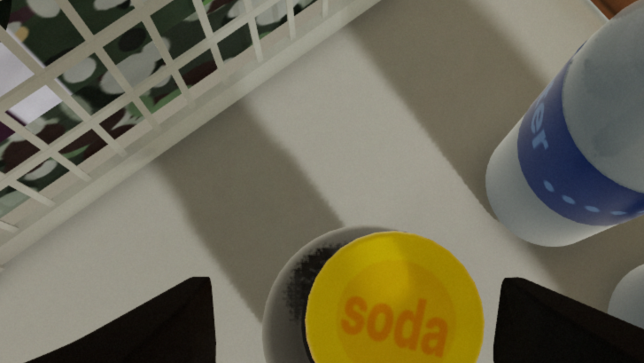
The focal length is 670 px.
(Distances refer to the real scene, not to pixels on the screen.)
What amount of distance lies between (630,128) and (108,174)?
199 mm

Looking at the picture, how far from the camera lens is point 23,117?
0.222m

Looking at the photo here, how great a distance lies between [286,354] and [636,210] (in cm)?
12.5

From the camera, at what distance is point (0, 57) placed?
0.190 m

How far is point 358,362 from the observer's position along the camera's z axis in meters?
0.101

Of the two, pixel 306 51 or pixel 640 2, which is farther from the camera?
pixel 306 51

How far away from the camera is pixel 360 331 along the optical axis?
102mm

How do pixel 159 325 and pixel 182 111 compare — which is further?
pixel 182 111

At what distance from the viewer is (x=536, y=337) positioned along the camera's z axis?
0.080 metres

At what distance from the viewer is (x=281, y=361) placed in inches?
5.75

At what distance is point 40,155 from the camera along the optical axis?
23.3cm

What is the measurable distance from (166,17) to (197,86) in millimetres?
70

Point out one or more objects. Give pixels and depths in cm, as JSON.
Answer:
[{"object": "white snack crate", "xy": [90, 178], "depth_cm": 27.5}]

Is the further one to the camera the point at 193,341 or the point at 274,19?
the point at 274,19

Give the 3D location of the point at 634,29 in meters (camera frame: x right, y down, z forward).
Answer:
(0.076, -0.037, 0.164)

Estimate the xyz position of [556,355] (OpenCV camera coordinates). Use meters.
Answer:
(0.026, 0.019, 0.074)

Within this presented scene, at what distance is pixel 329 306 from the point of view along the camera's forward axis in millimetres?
103
